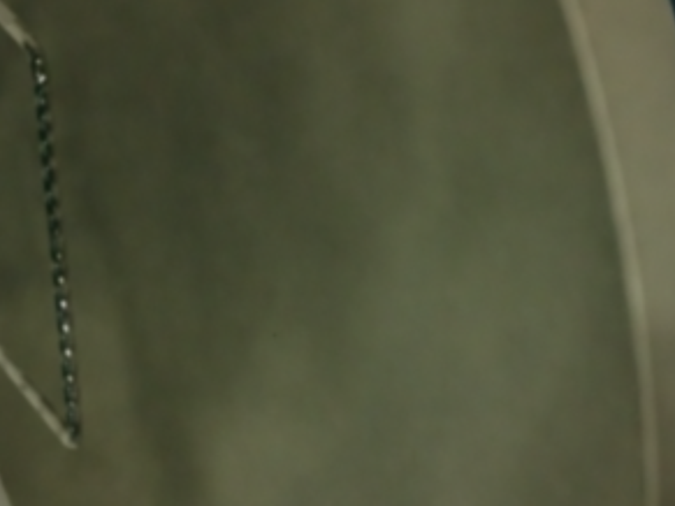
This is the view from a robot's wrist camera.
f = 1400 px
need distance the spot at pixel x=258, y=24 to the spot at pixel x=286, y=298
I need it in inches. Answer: Just about 1.6 inches.
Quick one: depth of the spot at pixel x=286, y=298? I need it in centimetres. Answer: I'd say 20.9 centimetres.
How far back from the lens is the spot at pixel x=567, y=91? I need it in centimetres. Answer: About 14.4 centimetres.
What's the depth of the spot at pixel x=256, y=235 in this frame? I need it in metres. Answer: It's roughly 0.212 metres from the lens.
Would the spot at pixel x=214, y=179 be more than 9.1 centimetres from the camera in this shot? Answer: Yes
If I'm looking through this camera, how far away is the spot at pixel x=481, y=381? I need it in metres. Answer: It's roughly 0.170 metres from the lens.
